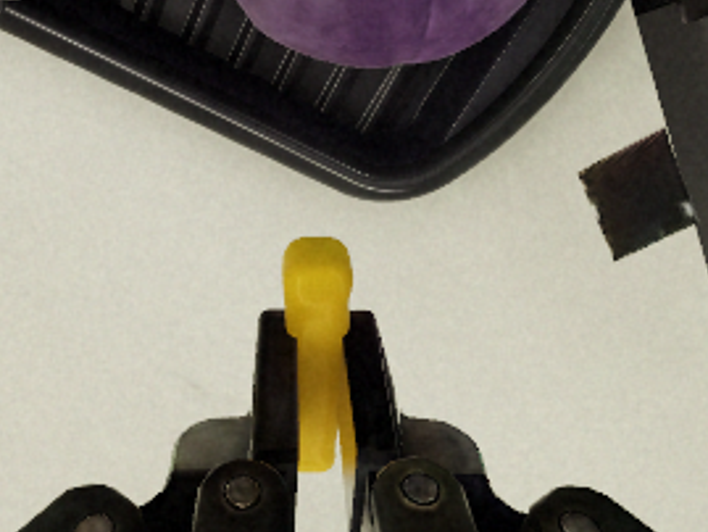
i need the depth for the spot at (203, 304)
(Unit: millimeters) Tell me briefly.
=> In camera coordinates, the spot at (203, 304) has a depth of 270mm.
Distance of the spot at (501, 446) from the lens (millimeters)? Tell me briefly.
=> From the viewpoint of this photo, the spot at (501, 446) is 342mm away.
Is the camera closer to the spot at (551, 11) than to the spot at (27, 293)? Yes or no?
=> yes
Tell me if the spot at (285, 285) is farther away than the spot at (261, 212). Yes or no?
=> no
Using depth, how far is the spot at (551, 11) from the spot at (203, 304) (millimeters)? Tell me briefly.
=> The estimated distance from the spot at (203, 304) to the spot at (551, 11) is 175mm.
The spot at (619, 206) — depth (millimeters)? Tell me briefly.
=> The camera is separated from the spot at (619, 206) by 267mm.
Length of the straight line joining the spot at (261, 212) and the spot at (285, 285) (millimeters)? Tell me briefly.
=> The actual distance between the spot at (261, 212) and the spot at (285, 285) is close to 151mm.
